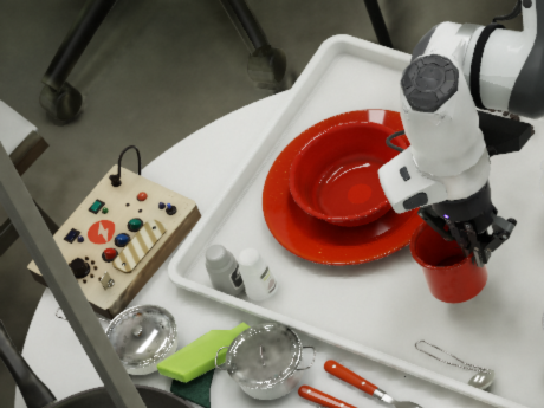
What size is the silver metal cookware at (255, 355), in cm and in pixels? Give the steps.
Physical span ≈ 9.8 cm
Edge pixels: (226, 355), (300, 355)
Span in the image = 300 − 226 = 74 px
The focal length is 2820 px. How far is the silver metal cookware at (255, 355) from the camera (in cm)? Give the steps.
Depth = focal length × physical span / span in the image = 2820 × 9.8 / 74 = 373.5 cm
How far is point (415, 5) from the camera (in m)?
4.932
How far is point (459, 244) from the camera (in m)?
3.489
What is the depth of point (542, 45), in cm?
327.4
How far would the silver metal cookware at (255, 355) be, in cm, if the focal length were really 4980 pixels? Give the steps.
Depth = focal length × physical span / span in the image = 4980 × 9.8 / 74 = 659.5 cm
